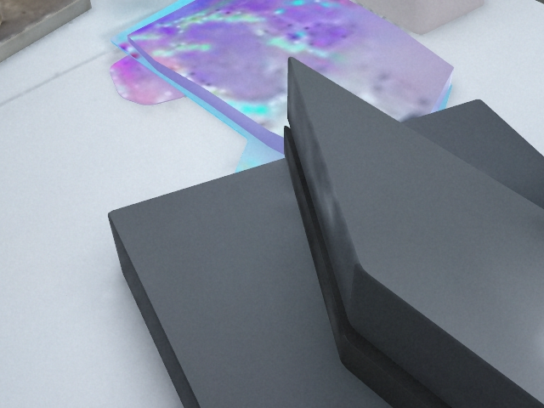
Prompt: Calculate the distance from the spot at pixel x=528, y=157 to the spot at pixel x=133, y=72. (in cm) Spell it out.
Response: Fifty-seven centimetres

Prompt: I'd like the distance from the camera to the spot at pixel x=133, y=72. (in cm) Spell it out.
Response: One hundred seven centimetres

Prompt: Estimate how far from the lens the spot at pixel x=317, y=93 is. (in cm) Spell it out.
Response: Sixty-nine centimetres

